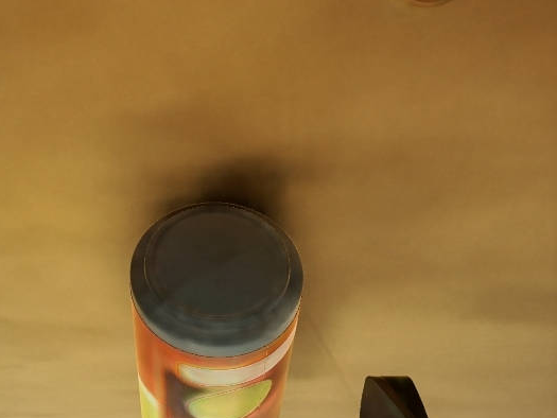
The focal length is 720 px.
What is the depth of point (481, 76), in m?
0.100
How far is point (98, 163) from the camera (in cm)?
12.8
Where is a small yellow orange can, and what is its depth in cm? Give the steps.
Pixel: (239, 355)
Endpoints: (134, 338), (293, 338)
Size in pixels = 293 − 134 = 159 px
True size ≈ 2.6 cm
Distance = focal length × true size / size in pixels = 720 × 2.6 / 159 = 11.8 cm
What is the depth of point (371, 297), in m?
0.139
